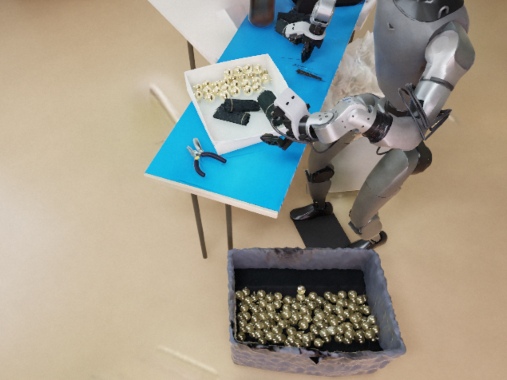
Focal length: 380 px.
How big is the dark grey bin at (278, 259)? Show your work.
Physical span ≈ 54.1 cm
Edge pixels: (228, 314), (394, 309)
Span in pixels = sqrt((394 - 228)^2 + (314 - 309)^2) = 166 px
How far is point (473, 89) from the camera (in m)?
2.208
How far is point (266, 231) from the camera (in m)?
1.793
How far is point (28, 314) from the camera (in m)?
1.657
